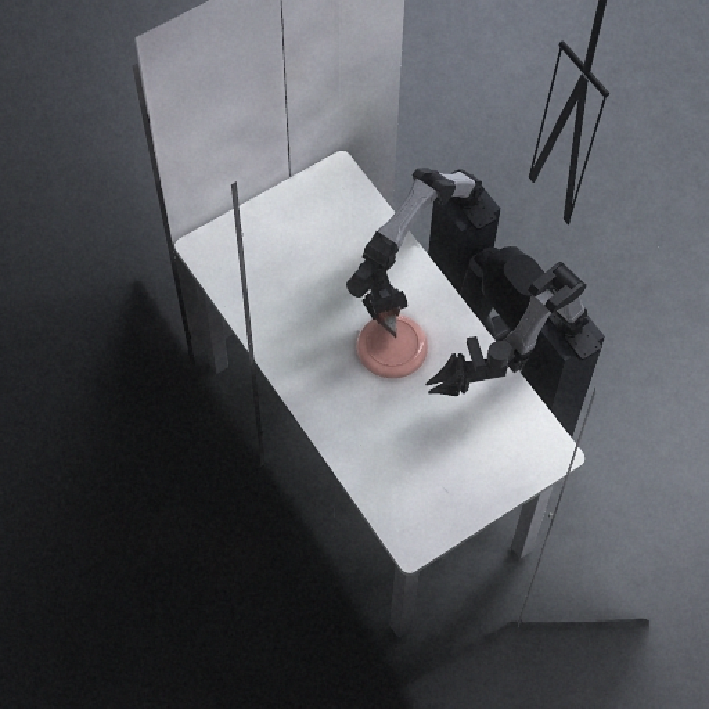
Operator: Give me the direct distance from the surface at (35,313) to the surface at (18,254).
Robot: 0.8 ft
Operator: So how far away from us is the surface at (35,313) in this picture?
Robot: 17.8 ft
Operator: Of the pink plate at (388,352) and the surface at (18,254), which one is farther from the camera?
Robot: The surface at (18,254)
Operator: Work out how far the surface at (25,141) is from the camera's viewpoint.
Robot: 18.7 ft
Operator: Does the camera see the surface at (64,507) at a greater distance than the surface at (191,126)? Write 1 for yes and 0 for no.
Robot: 1
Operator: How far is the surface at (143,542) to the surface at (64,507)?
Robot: 0.9 ft
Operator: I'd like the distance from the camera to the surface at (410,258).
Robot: 15.3 ft
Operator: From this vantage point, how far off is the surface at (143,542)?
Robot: 16.6 ft
